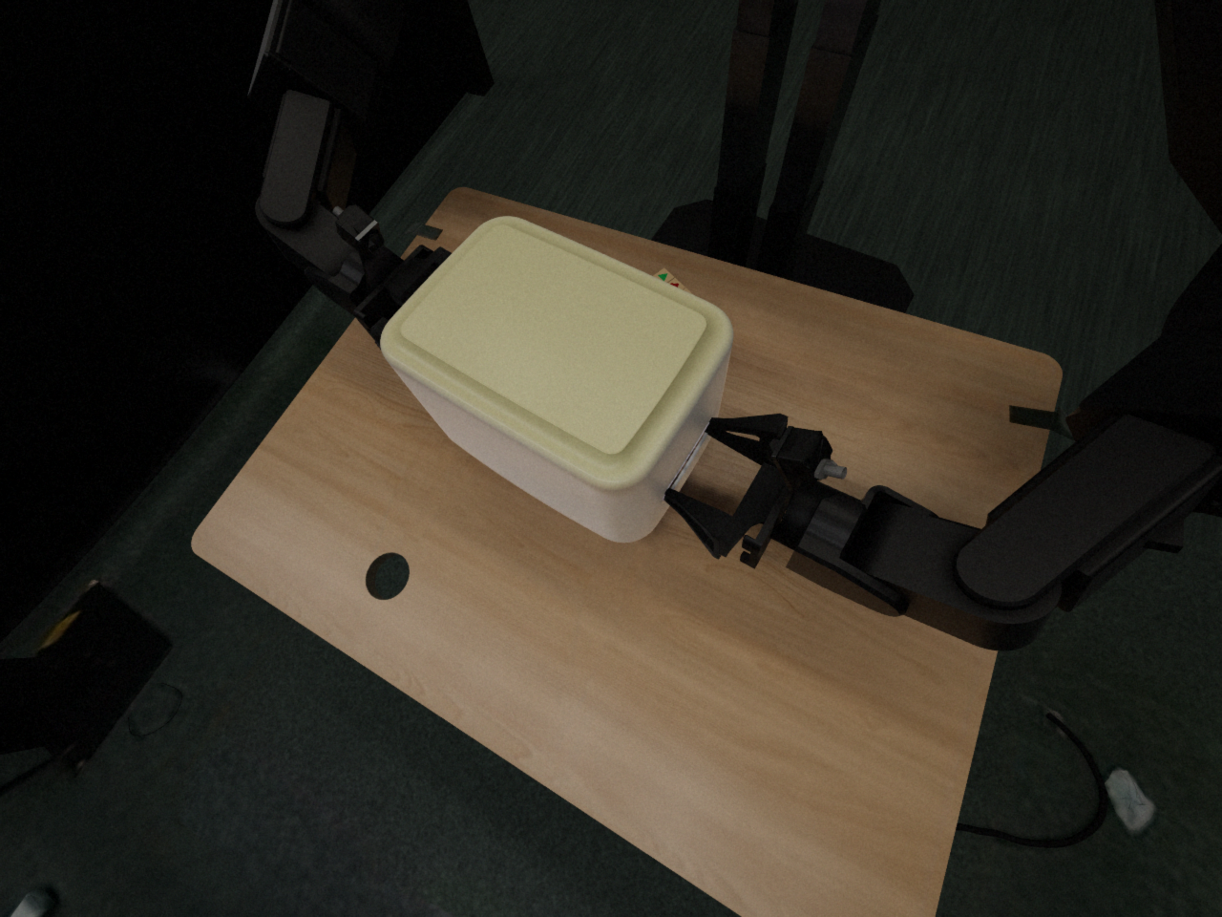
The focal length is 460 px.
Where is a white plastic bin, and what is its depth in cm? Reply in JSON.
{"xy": [566, 360], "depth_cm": 32.8}
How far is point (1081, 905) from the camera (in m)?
0.82
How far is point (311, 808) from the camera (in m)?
1.02
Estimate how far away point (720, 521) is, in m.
0.34
